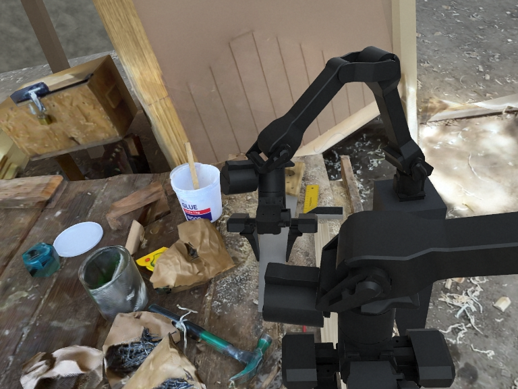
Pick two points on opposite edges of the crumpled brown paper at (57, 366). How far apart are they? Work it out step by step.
Actual span ≈ 13.8 cm
Edges: (22, 366), (102, 366)
Span in the image = 102 − 22 = 80 px
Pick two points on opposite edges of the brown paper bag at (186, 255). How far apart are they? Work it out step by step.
Actual span ≈ 17.7 cm
Edges: (151, 273), (222, 238)
Span in the image = √((222 − 151)² + (273 − 238)²) = 79 px
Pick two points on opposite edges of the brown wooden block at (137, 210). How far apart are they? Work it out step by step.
Actual span ≈ 15.9 cm
Edges: (109, 225), (165, 196)
Span in the image = √((165 − 109)² + (225 − 196)²) = 63 px
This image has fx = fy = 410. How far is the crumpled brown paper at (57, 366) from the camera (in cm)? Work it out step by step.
Distance = focal length × actual span ÷ span in the image = 410 × 13.8 ÷ 80 = 70.7 cm
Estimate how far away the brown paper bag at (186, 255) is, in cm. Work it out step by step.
Distance = focal length × actual span ÷ span in the image = 410 × 17.7 ÷ 79 = 91.9 cm
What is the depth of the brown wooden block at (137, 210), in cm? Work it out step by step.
Distance = focal length × actual span ÷ span in the image = 410 × 15.9 ÷ 63 = 103.5 cm
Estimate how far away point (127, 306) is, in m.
0.806
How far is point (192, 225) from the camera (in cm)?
96.4
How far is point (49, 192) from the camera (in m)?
1.186
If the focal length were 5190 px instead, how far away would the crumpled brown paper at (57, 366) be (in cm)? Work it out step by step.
Distance = focal length × actual span ÷ span in the image = 5190 × 13.8 ÷ 80 = 895.3 cm
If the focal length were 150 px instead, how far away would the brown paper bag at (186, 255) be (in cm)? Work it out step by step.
Distance = focal length × actual span ÷ span in the image = 150 × 17.7 ÷ 79 = 33.6 cm
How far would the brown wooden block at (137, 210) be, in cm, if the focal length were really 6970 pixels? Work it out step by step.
Distance = focal length × actual span ÷ span in the image = 6970 × 15.9 ÷ 63 = 1759.1 cm
